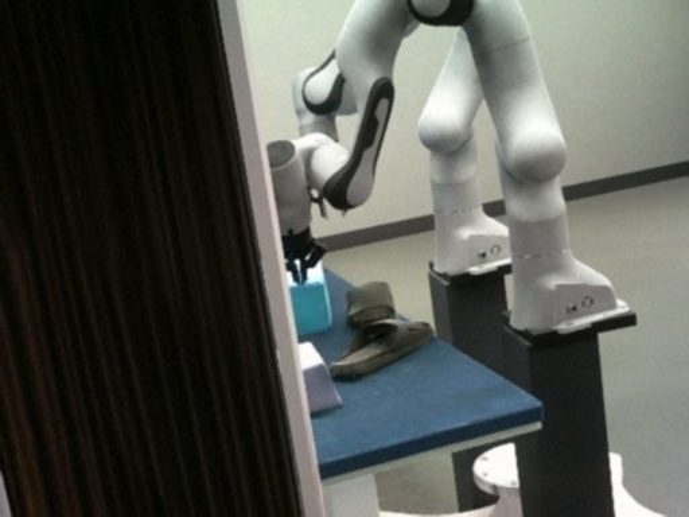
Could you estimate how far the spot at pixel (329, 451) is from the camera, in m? 1.77 metres
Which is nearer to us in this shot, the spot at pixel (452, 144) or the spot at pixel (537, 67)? the spot at pixel (537, 67)
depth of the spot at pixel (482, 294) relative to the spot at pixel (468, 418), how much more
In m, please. 0.80 metres
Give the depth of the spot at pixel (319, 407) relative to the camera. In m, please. 1.93 metres
